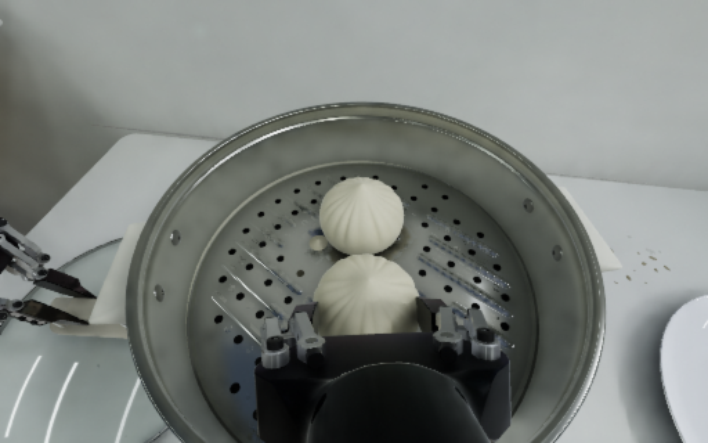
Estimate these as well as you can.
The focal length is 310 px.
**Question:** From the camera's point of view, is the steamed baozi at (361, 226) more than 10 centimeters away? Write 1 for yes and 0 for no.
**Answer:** 1

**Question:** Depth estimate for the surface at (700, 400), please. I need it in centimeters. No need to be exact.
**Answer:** 32 centimeters

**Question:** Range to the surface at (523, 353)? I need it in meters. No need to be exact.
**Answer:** 0.23 meters

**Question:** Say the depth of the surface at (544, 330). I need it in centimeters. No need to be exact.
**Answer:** 23 centimeters

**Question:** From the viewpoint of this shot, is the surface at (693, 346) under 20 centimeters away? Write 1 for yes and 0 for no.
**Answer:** 0

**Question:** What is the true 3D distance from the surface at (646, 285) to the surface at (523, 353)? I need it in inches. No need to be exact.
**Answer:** 13 inches

